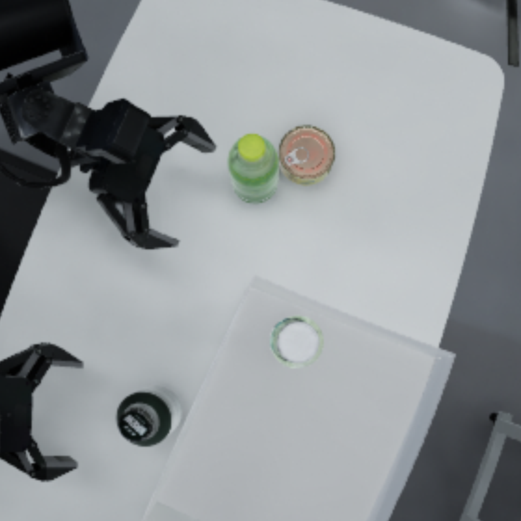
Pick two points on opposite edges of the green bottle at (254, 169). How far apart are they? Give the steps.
Physical size ≈ 5.7 cm
Opposite edges: (229, 169), (278, 169)
Apparent size = 278 − 229 = 49 px
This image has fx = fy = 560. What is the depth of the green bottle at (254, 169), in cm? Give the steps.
Distance = focal length × physical size / apparent size = 560 × 5.7 / 49 = 65.1 cm
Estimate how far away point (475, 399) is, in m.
1.39
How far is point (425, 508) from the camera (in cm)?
130.9
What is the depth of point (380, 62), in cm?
79.5
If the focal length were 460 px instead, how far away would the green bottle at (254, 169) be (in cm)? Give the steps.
Distance = focal length × physical size / apparent size = 460 × 5.7 / 49 = 53.5 cm
